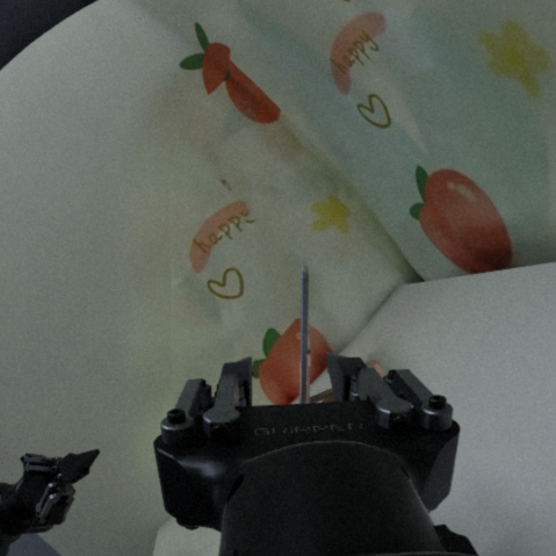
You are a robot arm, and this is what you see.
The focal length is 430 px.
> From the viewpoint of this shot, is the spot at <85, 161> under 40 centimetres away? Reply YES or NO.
NO
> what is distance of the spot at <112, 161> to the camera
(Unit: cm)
66.7 centimetres
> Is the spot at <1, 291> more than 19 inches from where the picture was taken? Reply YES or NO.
YES
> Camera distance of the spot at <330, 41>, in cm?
47.7 centimetres
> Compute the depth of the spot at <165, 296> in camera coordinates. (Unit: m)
0.668 metres
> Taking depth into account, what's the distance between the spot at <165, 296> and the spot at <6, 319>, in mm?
288 millimetres
